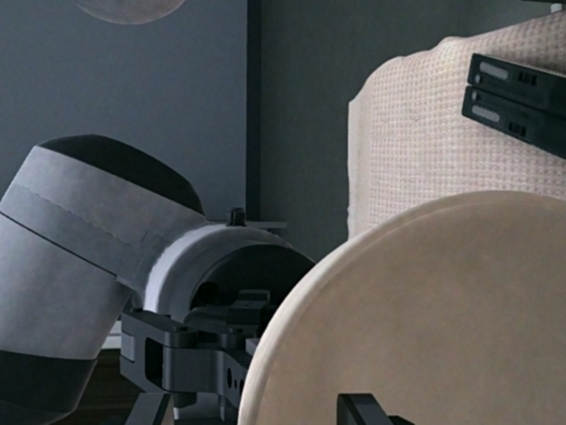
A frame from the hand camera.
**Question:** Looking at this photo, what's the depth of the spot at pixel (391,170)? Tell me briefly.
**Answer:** The camera is separated from the spot at pixel (391,170) by 35.9 in.

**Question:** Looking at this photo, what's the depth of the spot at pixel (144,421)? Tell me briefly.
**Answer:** The camera is separated from the spot at pixel (144,421) by 5.3 in.

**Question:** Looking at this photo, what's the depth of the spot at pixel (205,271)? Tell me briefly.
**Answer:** The camera is separated from the spot at pixel (205,271) by 13.0 in.

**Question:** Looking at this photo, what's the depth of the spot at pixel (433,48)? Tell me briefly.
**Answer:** The camera is separated from the spot at pixel (433,48) by 32.2 in.

